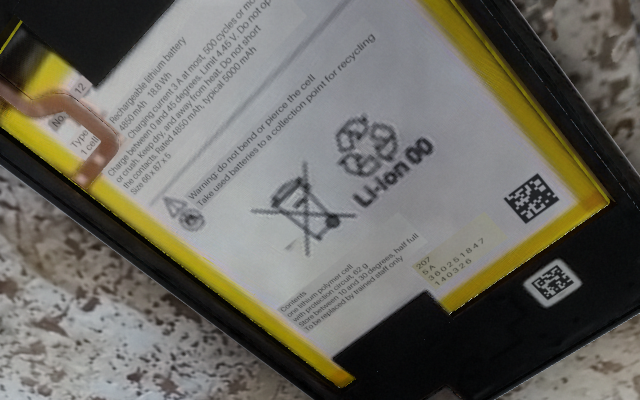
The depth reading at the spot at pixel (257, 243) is 3.1 inches.
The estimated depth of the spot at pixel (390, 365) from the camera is 3.5 inches.
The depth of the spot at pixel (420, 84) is 2.6 inches.
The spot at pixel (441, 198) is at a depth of 2.9 inches.
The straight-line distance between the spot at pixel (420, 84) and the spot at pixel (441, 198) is 0.7 inches.
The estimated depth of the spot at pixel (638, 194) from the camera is 2.9 inches.
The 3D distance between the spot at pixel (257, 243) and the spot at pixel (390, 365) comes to 1.4 inches.
